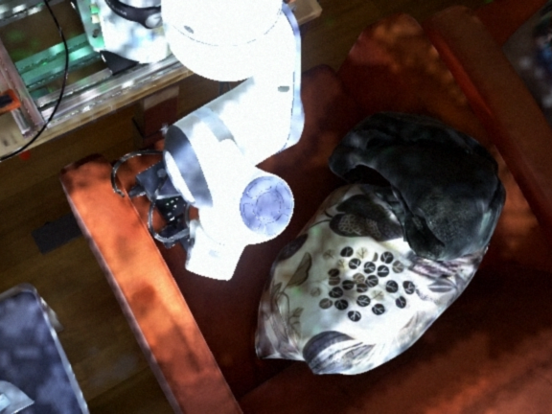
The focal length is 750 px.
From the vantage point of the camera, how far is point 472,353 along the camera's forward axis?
1.14 meters

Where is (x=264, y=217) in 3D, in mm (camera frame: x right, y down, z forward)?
(-13, 11, 853)

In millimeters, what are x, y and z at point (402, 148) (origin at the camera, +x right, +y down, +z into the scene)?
(199, -93, 1194)

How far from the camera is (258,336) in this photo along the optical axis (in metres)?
1.38

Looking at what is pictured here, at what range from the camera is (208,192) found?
873mm

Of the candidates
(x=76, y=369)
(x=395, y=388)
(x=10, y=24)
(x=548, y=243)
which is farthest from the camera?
(x=76, y=369)

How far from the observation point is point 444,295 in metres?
1.18

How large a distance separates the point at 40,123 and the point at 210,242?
0.38 meters

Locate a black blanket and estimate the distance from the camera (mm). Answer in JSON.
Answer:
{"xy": [408, 151], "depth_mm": 1164}

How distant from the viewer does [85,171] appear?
1258 millimetres

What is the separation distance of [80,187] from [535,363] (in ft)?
2.51

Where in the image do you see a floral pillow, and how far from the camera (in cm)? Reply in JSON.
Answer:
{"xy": [330, 301], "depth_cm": 113.5}

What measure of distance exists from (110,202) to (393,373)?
535mm

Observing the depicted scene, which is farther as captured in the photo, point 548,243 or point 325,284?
point 548,243

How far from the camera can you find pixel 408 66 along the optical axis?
1.42m

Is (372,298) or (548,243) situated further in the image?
(548,243)

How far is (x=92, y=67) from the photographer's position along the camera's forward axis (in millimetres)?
1226

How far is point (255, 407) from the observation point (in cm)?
124.5

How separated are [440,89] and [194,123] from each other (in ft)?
2.26
